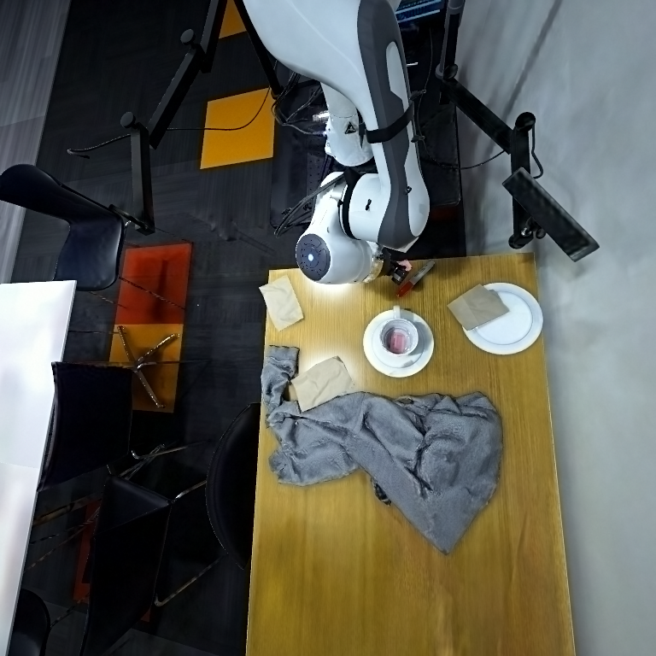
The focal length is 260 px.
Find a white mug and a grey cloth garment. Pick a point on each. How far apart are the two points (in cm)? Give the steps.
White mug: at (411, 333), depth ≈ 66.6 cm
Grey cloth garment: at (438, 445), depth ≈ 57.3 cm
Offset in the image plane ≈ 24.7 cm
Depth offset = 66.6 - 57.3 = 9.3 cm
Distance = √(offset in the image plane² + depth offset²) = √(24.7² + 9.3²) = 26.4 cm
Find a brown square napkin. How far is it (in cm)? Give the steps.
Position in the image: (486, 306)
Edge pixels: (468, 290), (487, 321)
Span in the image = √((487 - 468)² + (321 - 290)²) = 36 px
True span ≈ 9.4 cm
Depth = focal length × true span / span in the image = 260 × 9.4 / 36 = 67.9 cm
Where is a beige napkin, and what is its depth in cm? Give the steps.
Position in the image: (284, 313)
Edge pixels: (268, 309), (296, 297)
Span in the image = √((296 - 268)² + (309 - 297)²) = 30 px
True span ≈ 10.1 cm
Depth = focal length × true span / span in the image = 260 × 10.1 / 30 = 87.5 cm
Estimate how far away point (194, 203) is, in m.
1.980
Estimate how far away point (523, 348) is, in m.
0.649
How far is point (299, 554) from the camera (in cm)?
69.8
